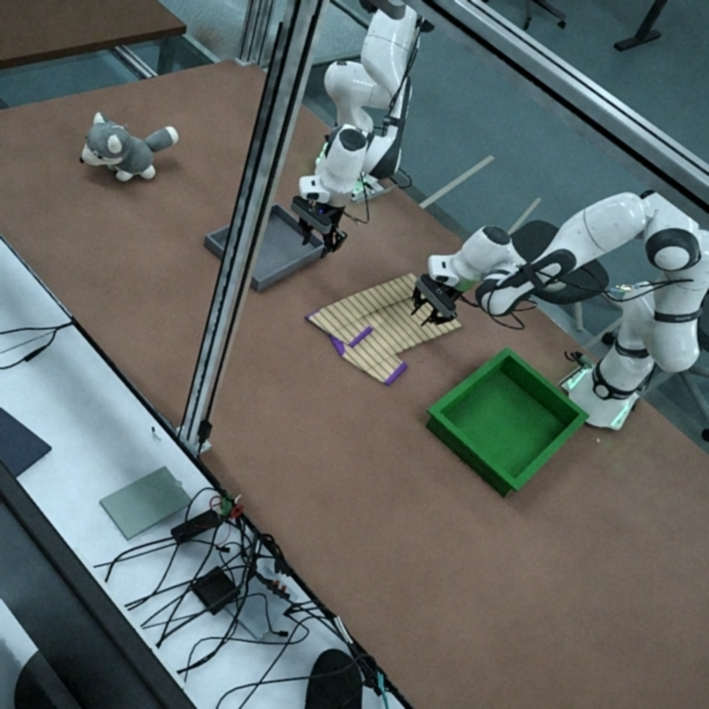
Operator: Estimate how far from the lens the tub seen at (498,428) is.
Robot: The camera is 7 ft from the tub seen at (498,428).
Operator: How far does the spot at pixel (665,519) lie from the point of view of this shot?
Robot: Approximately 7 ft.
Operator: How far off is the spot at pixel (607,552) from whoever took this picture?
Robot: The depth is 7 ft.
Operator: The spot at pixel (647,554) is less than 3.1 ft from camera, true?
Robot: No.
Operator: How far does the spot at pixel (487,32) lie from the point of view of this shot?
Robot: Its depth is about 3 ft.
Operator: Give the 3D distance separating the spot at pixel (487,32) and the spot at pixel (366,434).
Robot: It's about 4 ft.
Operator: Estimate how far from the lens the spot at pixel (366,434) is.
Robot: It's about 7 ft away.
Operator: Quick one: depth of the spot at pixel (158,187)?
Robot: 8 ft.
